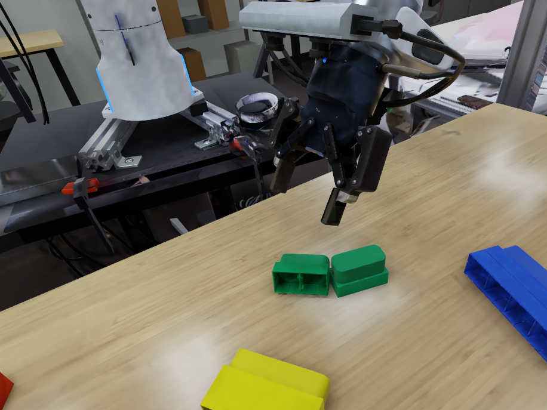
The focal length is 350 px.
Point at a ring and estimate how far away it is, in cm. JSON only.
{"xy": [252, 110], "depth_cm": 73.6}
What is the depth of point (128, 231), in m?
0.91
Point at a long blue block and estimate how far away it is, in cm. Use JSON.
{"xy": [515, 304], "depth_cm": 36.6}
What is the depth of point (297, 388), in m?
0.29
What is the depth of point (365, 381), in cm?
32.6
